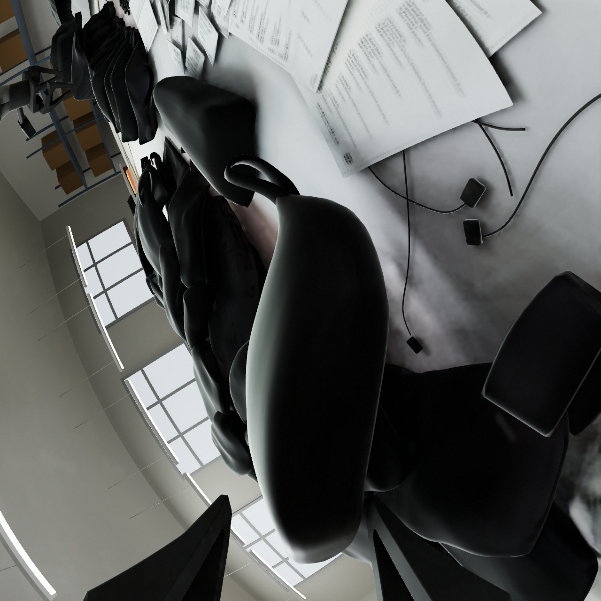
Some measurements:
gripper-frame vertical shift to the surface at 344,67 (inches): up: 7.2
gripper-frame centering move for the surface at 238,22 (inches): left: 1.5; up: 9.7
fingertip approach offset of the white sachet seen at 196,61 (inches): 5.8
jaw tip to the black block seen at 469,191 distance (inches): 5.6
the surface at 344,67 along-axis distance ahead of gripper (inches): 1.4
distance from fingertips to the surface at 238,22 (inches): 10.3
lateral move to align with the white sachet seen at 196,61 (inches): left: 3.5
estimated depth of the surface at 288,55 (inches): 4.4
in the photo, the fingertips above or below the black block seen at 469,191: below
